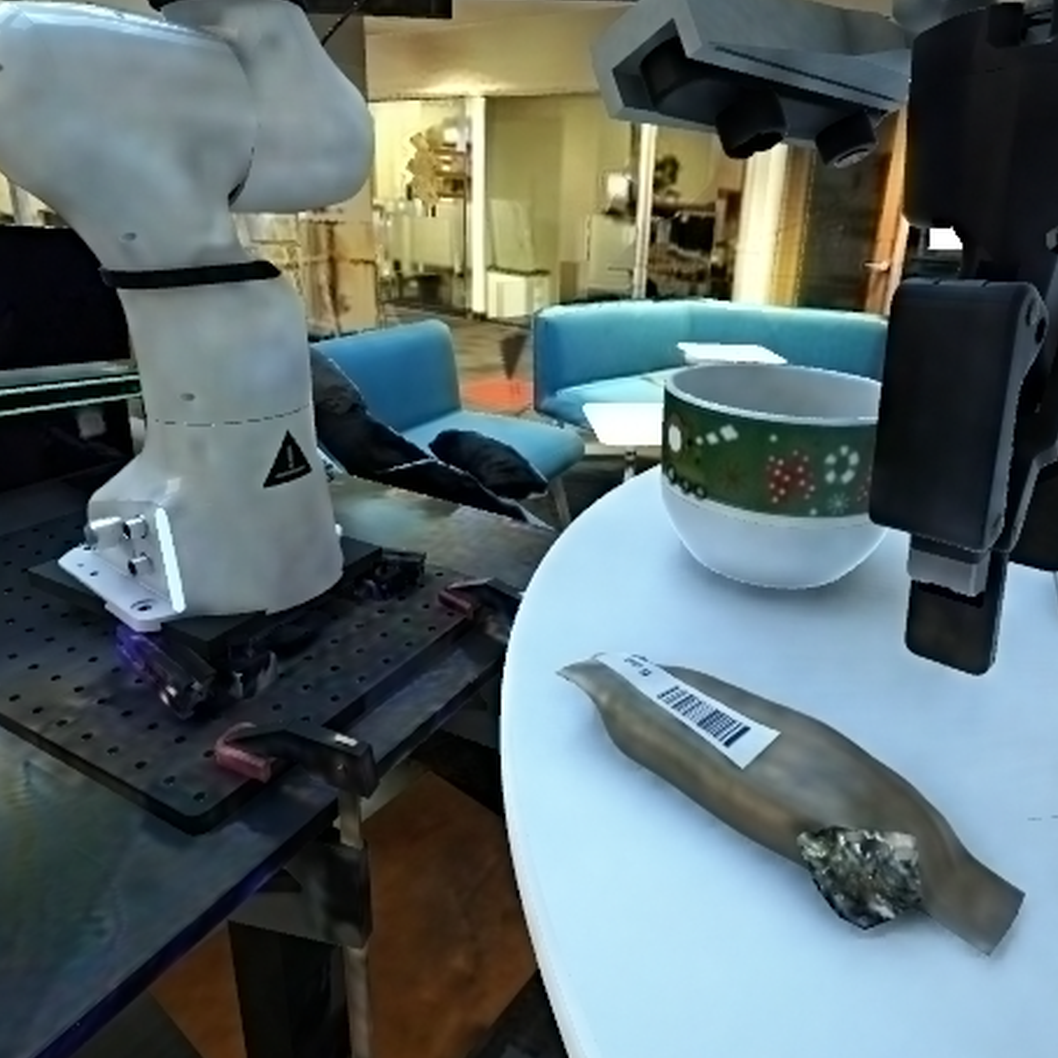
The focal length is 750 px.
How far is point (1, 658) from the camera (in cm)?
53.7
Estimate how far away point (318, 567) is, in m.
0.576
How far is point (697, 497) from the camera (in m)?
0.346
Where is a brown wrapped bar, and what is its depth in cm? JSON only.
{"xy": [910, 851], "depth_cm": 19.8}
